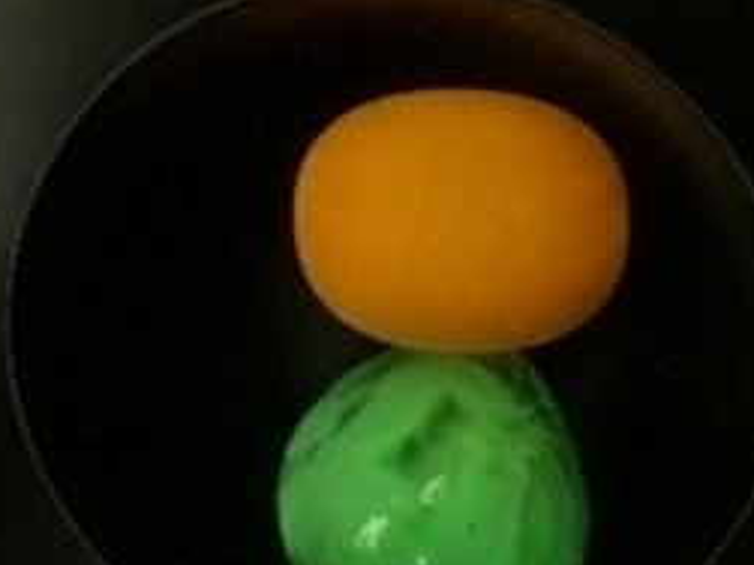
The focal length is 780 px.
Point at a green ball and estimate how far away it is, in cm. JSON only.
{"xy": [452, 554], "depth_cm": 16.1}
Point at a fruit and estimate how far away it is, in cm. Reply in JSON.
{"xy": [485, 172], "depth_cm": 14.6}
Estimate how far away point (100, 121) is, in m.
0.16
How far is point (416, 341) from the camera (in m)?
0.17
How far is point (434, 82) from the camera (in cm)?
19.7
